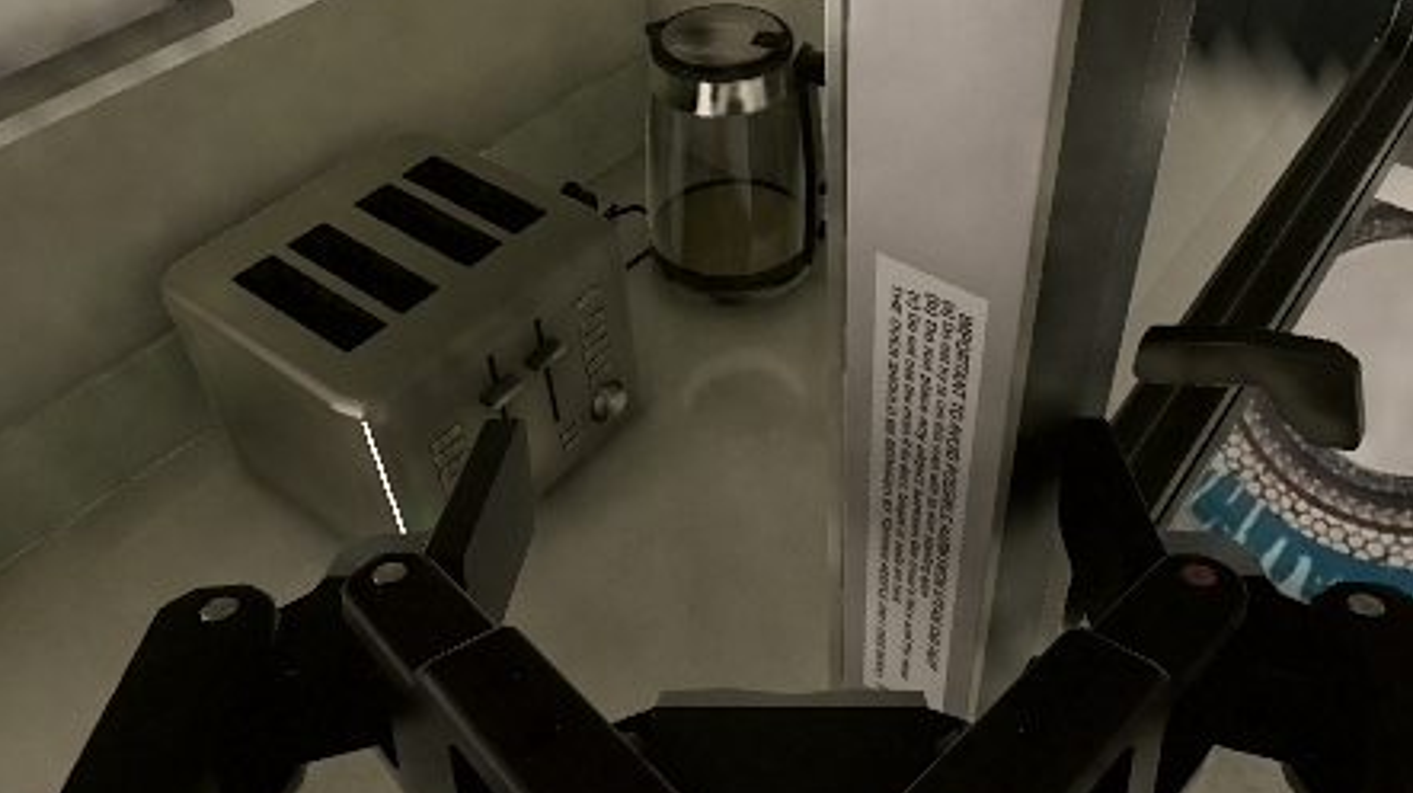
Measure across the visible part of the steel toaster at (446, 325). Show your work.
Actual size ≈ 36.3 cm
Endpoints: (227, 435), (619, 239)
Size in pixels = √((619 − 227)² + (435 − 239)²) = 438 px
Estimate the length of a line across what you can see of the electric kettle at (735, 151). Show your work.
Actual size ≈ 26.9 cm
Endpoints: (733, 3), (738, 290)
Size in pixels = √((738 − 733)² + (290 − 3)²) = 287 px
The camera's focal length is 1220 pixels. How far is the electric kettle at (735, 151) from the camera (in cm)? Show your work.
Distance = focal length × actual size ÷ size in pixels = 1220 × 26.9 ÷ 287 = 114.3 cm
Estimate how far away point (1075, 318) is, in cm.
17.0
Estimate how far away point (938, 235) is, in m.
0.15
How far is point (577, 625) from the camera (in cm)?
92.2
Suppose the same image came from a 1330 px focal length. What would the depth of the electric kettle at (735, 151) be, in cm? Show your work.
Distance = focal length × actual size ÷ size in pixels = 1330 × 26.9 ÷ 287 = 124.7 cm
